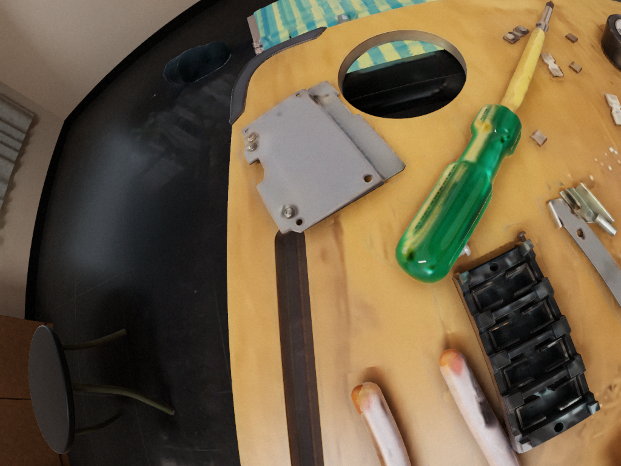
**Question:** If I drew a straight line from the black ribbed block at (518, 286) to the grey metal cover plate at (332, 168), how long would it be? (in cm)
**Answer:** 10.4 cm

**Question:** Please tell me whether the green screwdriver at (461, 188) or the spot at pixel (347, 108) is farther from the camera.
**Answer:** The spot at pixel (347, 108)

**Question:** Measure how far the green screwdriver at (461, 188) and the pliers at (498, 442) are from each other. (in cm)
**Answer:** 10.1 cm

